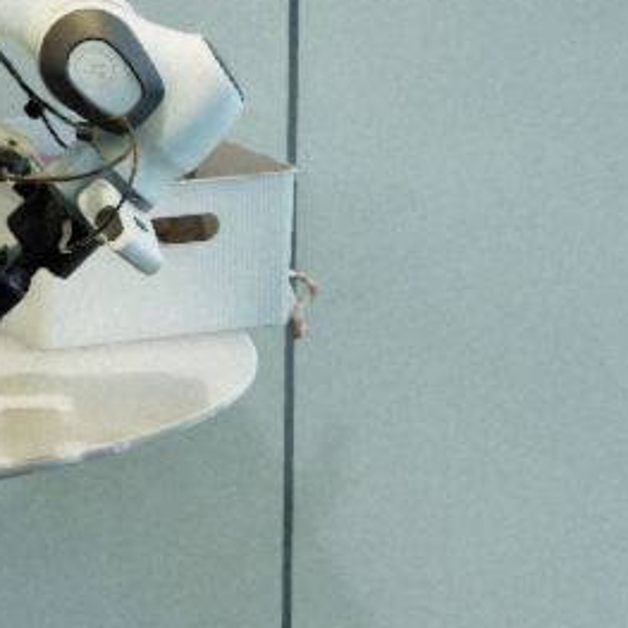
Where along the depth axis is the spot at pixel (624, 218), counting from the camera? I need it in cm. Approx. 392 cm
What is the depth value of the spot at pixel (130, 134)? I need it in cm. Approx. 293 cm
Which one's further back, the spot at pixel (27, 426) or the spot at pixel (304, 139)? The spot at pixel (304, 139)
i need the depth for the spot at pixel (34, 583)
I need it in cm. Approx. 414 cm
Now find how far the spot at pixel (419, 476) is from the spot at pixel (101, 473). I need it in cm. Approx. 37 cm
Camera distance of the spot at pixel (419, 476)? I need it in cm. Approx. 404 cm
Depth to the spot at pixel (101, 473), please. I need it in cm. Approx. 410 cm
How far off is the spot at pixel (624, 218) from the spot at pixel (304, 139)? I need it in cm. Approx. 37 cm
